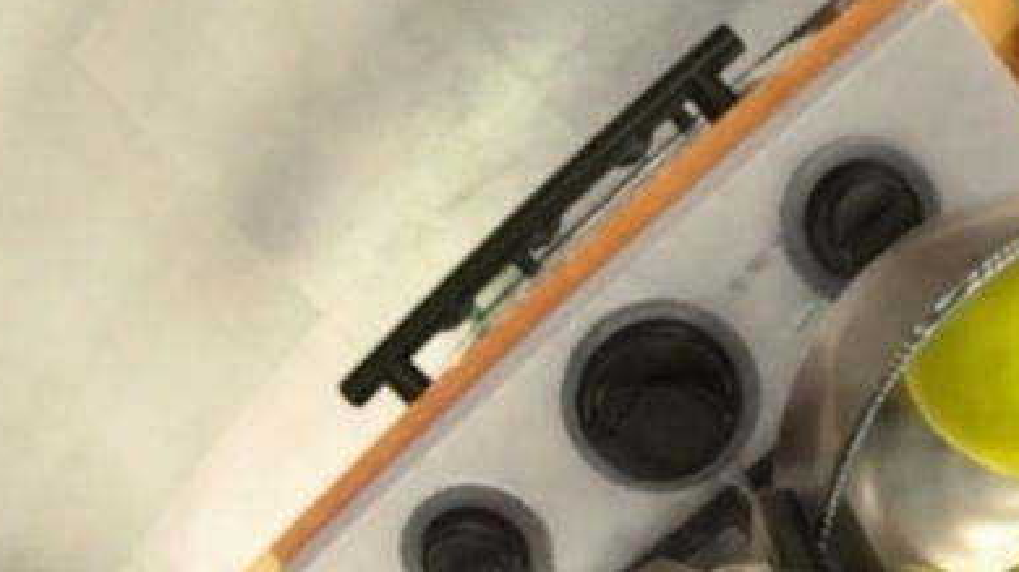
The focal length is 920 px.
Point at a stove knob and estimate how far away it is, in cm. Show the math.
Position in the image: (636, 406)
Edges: (575, 400), (742, 400)
Apparent span = 742 − 575 = 167 px
Actual span ≈ 4.9 cm
Distance from the camera = focal length × actual span ÷ apparent span = 920 × 4.9 ÷ 167 = 27.0 cm
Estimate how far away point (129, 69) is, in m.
0.79
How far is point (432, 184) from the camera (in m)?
0.83
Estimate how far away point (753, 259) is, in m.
0.26
